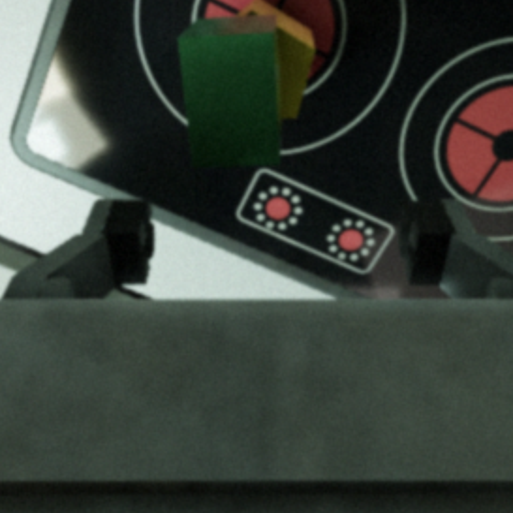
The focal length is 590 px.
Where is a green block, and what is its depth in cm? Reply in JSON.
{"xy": [233, 59], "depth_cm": 16.2}
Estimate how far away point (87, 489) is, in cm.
8.7
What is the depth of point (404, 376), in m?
0.10
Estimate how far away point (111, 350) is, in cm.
10.5
